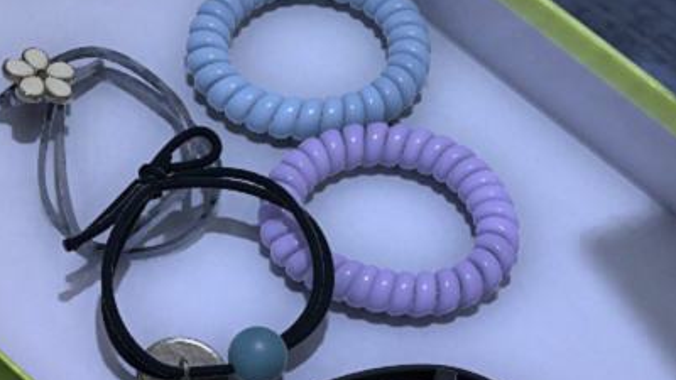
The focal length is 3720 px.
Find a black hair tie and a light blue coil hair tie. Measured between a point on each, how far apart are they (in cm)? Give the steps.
Black hair tie: at (174, 365), depth: about 77.0 cm
Light blue coil hair tie: at (416, 48), depth: about 83.1 cm
Gap in the image plane: about 8.6 cm
Depth gap = 83.1 - 77.0 = 6.1 cm
Distance = sqrt(gap in the image plane^2 + depth gap^2) = sqrt(8.6^2 + 6.1^2) = 10.5 cm
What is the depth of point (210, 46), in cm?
82.8
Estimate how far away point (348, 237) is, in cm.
80.3
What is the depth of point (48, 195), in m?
0.802
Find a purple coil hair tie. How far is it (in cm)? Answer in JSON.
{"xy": [480, 271], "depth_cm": 78.9}
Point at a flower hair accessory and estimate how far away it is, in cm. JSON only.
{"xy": [51, 78], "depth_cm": 81.1}
